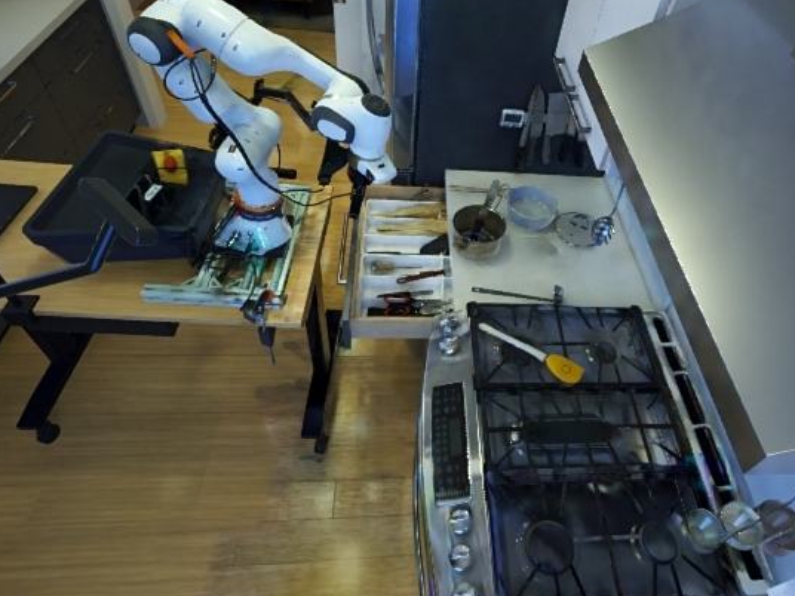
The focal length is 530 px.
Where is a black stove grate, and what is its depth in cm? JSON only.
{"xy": [687, 460], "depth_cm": 127.8}
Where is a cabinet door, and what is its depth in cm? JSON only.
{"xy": [579, 12], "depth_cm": 146.0}
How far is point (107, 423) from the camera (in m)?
2.117
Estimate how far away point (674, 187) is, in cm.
69.3
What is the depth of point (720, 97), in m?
0.763
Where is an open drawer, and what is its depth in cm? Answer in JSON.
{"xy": [352, 325], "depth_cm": 161.2}
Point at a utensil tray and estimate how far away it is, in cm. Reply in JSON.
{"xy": [407, 245], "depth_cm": 193.2}
